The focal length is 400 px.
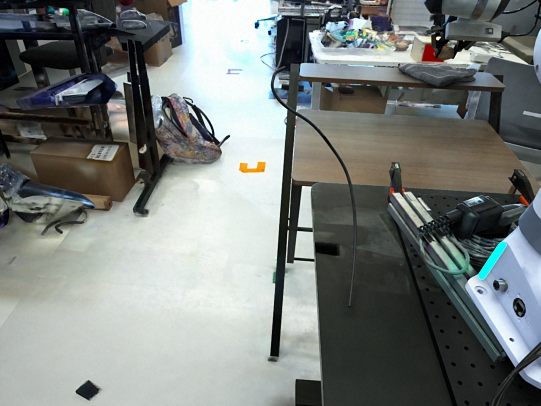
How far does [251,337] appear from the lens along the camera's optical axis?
144.9cm

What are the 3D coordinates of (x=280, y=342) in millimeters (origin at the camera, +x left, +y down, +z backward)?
(-34, 501, -1435)

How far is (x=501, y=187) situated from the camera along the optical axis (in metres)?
1.002

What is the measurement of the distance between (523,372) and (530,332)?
0.048 m

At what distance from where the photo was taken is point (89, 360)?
1354 mm

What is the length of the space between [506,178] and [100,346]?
138.0cm

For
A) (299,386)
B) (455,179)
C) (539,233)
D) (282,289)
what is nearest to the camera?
(539,233)

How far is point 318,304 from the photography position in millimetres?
605

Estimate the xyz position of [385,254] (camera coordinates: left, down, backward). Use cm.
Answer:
(-20.0, 9.0, -69.6)

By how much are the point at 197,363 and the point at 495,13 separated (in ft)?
4.306

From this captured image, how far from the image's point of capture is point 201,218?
1.996 metres

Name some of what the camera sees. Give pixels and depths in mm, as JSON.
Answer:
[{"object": "black blocky connector", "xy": [493, 215], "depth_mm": 672}, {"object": "grey towel", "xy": [446, 76], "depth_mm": 1207}]

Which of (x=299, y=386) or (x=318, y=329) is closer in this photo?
(x=318, y=329)

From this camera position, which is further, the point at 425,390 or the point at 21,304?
the point at 21,304

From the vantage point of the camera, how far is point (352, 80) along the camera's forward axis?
48.85 inches

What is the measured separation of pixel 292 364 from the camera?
4.484 feet

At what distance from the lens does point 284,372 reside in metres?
1.342

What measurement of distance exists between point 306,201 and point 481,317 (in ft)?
5.302
